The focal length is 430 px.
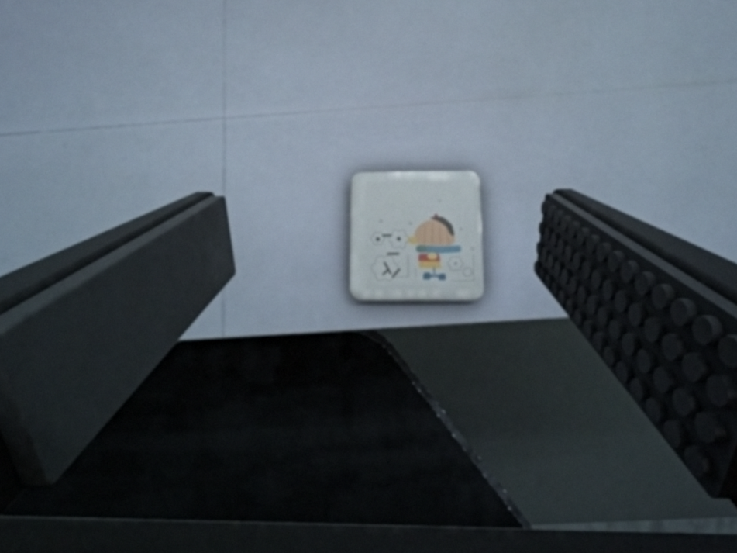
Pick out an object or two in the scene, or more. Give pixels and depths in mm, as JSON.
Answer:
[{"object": "white square block", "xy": [399, 222], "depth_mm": 183}]

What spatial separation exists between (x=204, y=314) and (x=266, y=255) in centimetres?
3.7

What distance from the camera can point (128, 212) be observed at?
0.644 ft

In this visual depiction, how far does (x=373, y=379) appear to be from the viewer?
377 millimetres

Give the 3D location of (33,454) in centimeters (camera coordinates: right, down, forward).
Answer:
(-3.7, 1.9, 4.9)

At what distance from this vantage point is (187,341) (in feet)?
1.28

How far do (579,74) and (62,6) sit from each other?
25.3 centimetres

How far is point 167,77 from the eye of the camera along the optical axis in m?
0.20

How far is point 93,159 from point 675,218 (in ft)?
0.87

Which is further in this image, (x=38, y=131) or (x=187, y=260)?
(x=38, y=131)

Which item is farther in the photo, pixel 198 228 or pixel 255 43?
pixel 255 43

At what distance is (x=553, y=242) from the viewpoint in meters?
0.09

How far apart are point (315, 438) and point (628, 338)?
0.35 meters

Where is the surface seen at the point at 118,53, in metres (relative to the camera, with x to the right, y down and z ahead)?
(-0.121, -0.109, 0.204)

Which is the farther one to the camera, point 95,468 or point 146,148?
point 95,468

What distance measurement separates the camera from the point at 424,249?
18.1cm

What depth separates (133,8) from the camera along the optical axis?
0.20 meters

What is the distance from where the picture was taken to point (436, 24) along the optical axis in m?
0.20
